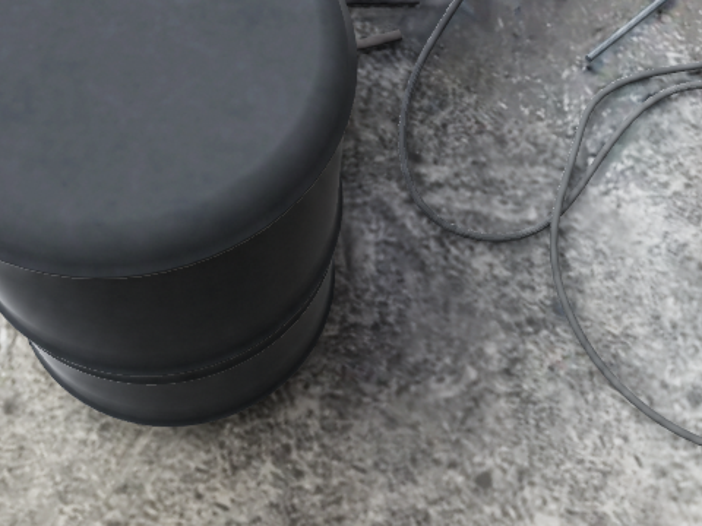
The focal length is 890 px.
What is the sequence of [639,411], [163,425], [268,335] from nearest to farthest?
1. [268,335]
2. [163,425]
3. [639,411]

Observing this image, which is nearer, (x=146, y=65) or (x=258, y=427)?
(x=146, y=65)

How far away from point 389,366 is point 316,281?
13.7 centimetres

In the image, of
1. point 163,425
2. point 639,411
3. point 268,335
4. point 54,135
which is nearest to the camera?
point 54,135

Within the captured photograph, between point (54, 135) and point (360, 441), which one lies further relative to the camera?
point (360, 441)

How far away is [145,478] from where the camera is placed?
0.559 m

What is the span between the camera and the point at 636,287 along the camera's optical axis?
0.613 meters

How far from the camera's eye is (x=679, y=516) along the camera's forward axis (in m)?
0.566

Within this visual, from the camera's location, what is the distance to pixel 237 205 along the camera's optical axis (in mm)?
331

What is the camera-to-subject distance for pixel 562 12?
0.675 metres

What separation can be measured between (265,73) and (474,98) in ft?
1.087

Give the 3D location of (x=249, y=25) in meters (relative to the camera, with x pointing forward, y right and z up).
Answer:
(0.359, -0.041, 0.095)

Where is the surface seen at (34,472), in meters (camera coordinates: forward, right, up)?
(0.559, -0.198, -0.131)

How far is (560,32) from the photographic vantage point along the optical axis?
2.197 feet

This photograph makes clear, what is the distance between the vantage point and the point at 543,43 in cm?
66.8

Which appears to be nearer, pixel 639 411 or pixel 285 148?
pixel 285 148

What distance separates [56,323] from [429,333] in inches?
10.56

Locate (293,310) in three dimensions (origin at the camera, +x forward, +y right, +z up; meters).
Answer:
(0.464, -0.030, -0.025)

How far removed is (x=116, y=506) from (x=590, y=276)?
1.132 ft

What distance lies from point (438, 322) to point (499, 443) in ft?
0.290

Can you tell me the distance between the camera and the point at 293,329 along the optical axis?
0.501m

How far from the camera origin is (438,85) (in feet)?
2.152

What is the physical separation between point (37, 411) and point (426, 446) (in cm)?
25.0
